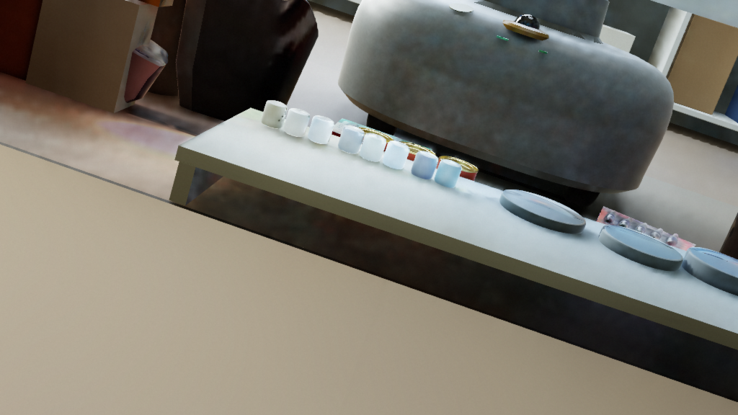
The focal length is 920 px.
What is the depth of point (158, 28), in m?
1.311
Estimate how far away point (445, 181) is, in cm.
111.1
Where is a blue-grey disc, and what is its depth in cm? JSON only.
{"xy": [630, 246], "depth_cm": 105.0}
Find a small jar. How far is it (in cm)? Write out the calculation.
Pixel: (372, 148)
Edges: (341, 136), (383, 151)
Span in pixels = √((383 − 341)² + (151 − 136)²) = 45 px
True span ≈ 5.5 cm
Distance = focal length × true span / span in pixels = 920 × 5.5 / 45 = 112.4 cm
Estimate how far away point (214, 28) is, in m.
1.277
